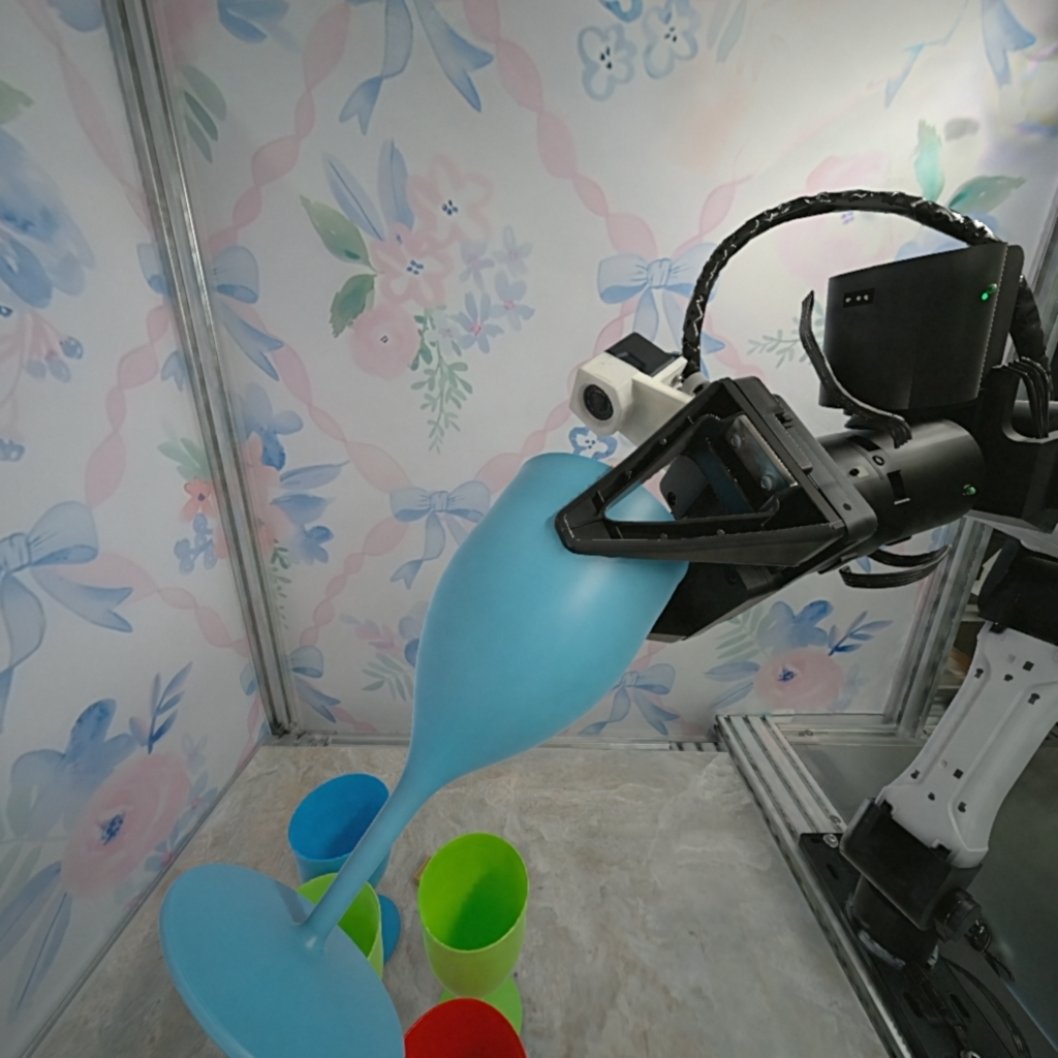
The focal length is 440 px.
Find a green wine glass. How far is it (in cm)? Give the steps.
Location: (485, 955)
Edge pixels: (422, 929), (523, 935)
Apparent size = sqrt((523 - 422)**2 + (935 - 929)**2) = 101 px
True size ~ 7.5 cm
Distance = focal length * true size / apparent size = 440 * 7.5 / 101 = 32.7 cm
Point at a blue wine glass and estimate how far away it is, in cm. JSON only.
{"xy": [497, 695], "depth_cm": 13.0}
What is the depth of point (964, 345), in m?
0.17
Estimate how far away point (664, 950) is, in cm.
43.2
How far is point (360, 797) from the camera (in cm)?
43.1
